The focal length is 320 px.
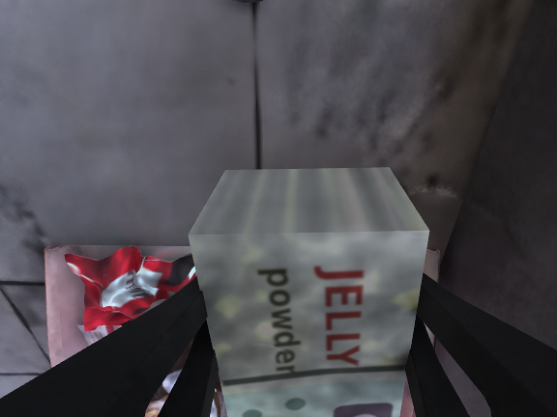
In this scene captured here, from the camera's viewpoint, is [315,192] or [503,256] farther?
[503,256]

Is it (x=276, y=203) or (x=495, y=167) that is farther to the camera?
(x=495, y=167)

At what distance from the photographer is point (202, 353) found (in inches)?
3.92

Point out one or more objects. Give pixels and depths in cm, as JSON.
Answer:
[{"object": "small carton", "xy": [350, 292], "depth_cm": 8.5}]

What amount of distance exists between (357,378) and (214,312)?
0.175ft

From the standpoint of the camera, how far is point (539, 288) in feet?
0.429

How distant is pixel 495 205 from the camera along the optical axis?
0.538ft

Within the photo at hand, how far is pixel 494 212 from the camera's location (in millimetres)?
165

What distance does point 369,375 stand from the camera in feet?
0.337

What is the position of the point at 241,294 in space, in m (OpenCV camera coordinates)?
(-0.010, 0.024, 0.088)

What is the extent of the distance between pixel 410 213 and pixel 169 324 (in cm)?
6.4

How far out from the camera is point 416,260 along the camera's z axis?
79 mm

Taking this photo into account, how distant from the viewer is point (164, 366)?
0.068 meters

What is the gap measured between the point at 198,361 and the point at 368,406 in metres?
0.063

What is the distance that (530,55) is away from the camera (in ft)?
0.461

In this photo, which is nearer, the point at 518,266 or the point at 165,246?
the point at 518,266

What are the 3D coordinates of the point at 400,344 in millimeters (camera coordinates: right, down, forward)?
(38, 42, 94)

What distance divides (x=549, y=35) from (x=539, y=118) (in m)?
0.036
